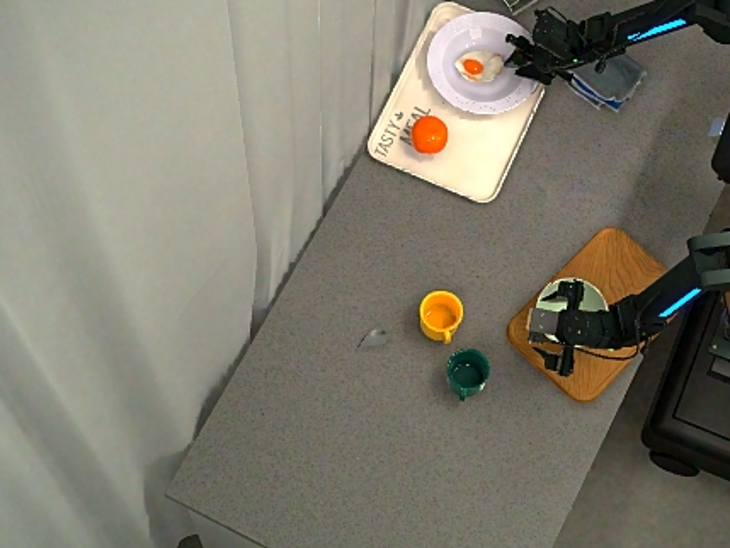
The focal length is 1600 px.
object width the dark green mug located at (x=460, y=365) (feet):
0.3
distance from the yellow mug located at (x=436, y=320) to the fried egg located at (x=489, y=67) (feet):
1.8
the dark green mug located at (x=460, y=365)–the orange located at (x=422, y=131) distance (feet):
1.5
